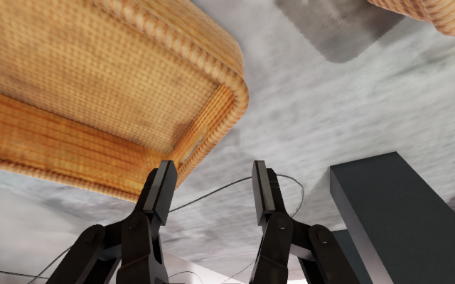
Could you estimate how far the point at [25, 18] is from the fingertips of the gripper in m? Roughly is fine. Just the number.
0.31

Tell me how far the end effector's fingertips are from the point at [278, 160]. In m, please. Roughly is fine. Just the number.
0.32

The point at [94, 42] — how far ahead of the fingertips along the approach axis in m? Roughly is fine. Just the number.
0.18

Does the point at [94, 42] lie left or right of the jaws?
left

